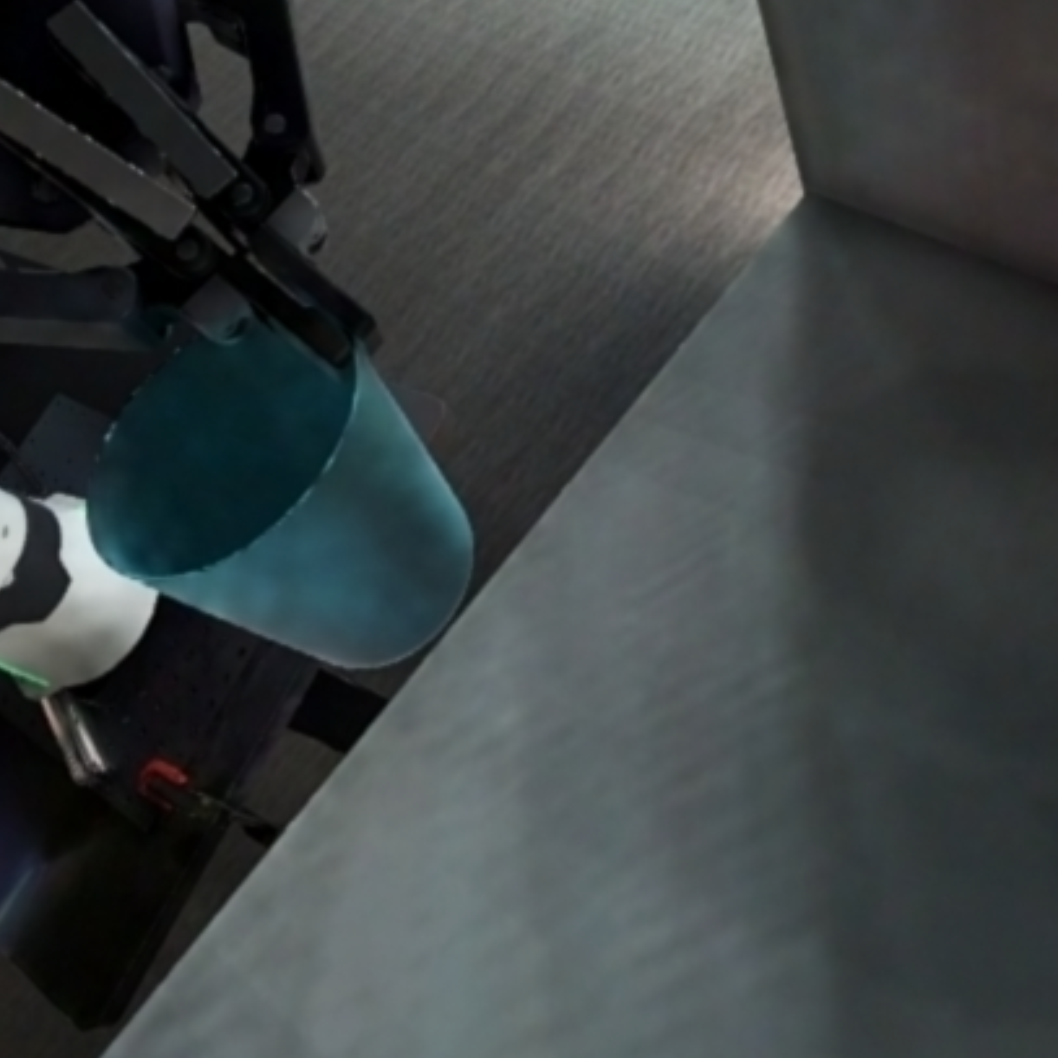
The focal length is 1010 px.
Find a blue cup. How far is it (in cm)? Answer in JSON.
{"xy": [328, 544], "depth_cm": 22.6}
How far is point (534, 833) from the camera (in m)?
0.18
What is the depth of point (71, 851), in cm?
88.6
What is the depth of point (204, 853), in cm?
84.9
